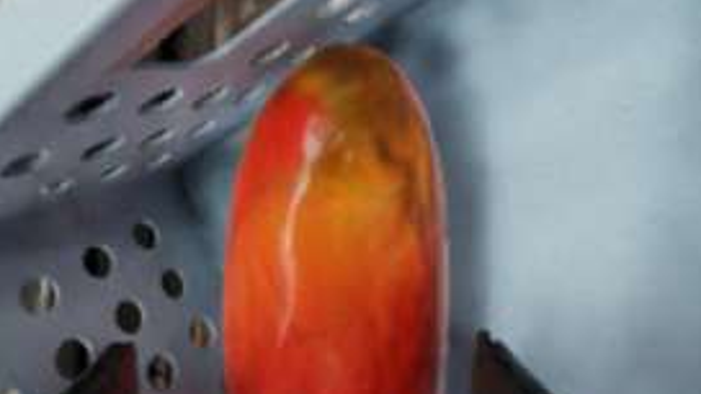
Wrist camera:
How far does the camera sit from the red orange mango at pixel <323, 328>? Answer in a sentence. The depth at the red orange mango at pixel <323, 328> is 9.2cm.
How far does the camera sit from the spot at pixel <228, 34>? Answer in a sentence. The depth at the spot at pixel <228, 34> is 13.3cm.
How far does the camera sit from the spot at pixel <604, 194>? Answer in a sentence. The depth at the spot at pixel <604, 194> is 11.7cm.
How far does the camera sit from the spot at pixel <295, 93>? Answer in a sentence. The depth at the spot at pixel <295, 93> is 9.0cm.
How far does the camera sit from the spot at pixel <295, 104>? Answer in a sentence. The depth at the spot at pixel <295, 104> is 8.9cm.
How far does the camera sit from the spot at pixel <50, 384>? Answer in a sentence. The depth at the spot at pixel <50, 384> is 10.0cm.
